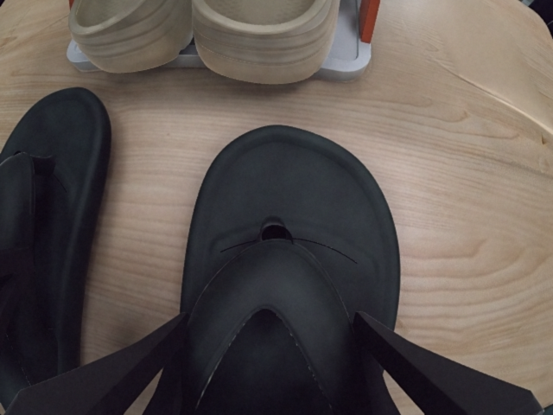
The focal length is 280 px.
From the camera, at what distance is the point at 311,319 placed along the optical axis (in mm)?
92

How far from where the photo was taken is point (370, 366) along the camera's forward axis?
8.8 centimetres

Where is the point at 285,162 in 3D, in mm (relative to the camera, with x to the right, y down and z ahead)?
(5, -23, 143)

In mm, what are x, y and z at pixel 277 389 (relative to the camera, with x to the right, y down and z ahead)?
(1, 93, 123)

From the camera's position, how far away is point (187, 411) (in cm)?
8.5

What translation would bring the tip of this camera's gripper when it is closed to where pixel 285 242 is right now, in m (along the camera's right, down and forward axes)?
(0.006, -0.034, 0.005)

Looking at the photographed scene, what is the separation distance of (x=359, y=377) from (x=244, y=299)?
0.176 feet

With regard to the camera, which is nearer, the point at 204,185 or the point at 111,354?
the point at 111,354

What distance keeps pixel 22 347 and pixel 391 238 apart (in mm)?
206

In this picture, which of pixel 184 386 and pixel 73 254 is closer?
pixel 184 386

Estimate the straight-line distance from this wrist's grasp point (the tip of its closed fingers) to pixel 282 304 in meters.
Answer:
0.018

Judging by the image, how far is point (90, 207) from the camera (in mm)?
136

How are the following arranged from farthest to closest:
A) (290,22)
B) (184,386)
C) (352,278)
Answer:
(352,278) > (290,22) > (184,386)

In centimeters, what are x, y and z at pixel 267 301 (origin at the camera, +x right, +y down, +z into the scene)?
(-0.3, 3.3, 9.4)

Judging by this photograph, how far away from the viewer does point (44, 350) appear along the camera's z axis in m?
0.104

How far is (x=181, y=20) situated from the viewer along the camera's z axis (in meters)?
0.139

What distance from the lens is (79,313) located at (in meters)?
0.135

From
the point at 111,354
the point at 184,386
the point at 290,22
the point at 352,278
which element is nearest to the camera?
the point at 111,354

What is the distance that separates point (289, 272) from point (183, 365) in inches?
2.11

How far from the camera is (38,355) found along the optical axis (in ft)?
0.325

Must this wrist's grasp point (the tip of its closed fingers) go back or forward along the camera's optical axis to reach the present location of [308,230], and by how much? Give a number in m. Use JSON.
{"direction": "forward", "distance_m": 0.031}

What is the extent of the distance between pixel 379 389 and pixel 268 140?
0.123 metres

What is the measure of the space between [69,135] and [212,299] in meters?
0.143

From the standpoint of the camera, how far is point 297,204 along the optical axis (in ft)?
0.462

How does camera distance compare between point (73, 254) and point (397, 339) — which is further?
point (73, 254)

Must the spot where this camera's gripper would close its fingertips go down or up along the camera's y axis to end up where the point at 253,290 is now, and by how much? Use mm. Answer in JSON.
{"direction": "up", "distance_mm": 19}

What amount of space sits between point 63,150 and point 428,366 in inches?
8.14
